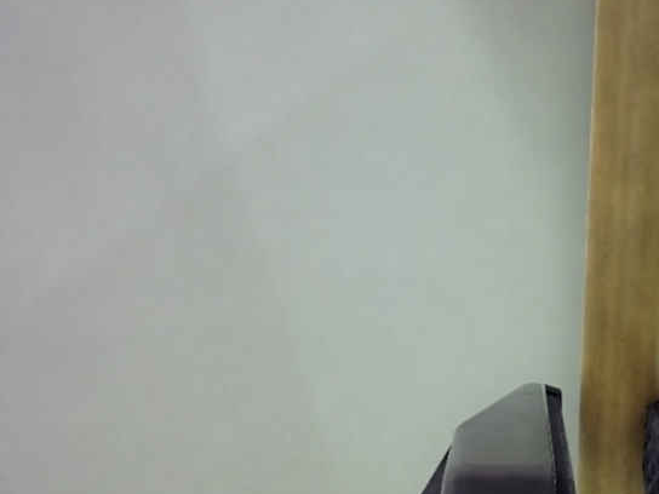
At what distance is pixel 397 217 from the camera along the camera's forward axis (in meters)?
0.148

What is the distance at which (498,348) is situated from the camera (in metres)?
0.151

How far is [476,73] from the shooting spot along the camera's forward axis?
0.459 feet

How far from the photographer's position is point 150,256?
6.11 inches

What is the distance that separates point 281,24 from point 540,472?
0.082m

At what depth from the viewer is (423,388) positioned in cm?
15.5

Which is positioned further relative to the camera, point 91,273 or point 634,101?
point 91,273

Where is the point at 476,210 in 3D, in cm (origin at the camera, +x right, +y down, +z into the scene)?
(1.8, -0.5, 14.6)

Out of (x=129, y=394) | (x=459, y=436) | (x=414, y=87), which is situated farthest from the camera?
(x=129, y=394)

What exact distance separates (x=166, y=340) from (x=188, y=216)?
0.70 inches

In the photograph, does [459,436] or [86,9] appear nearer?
[459,436]

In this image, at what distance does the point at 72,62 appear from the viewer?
0.148 meters

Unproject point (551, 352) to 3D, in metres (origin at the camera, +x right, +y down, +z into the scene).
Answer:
(0.028, 0.013, 0.150)

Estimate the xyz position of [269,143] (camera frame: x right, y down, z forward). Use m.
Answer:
(-0.007, -0.013, 0.147)

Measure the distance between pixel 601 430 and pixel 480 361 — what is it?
0.175 ft

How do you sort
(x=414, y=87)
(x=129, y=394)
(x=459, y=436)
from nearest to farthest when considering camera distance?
(x=459, y=436) → (x=414, y=87) → (x=129, y=394)

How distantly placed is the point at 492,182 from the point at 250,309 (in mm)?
36

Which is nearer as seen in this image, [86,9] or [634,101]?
[634,101]

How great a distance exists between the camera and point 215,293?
0.155 m

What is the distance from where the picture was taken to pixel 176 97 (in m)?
0.147

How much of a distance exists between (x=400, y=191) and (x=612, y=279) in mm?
57

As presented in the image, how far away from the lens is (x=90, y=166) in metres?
0.152
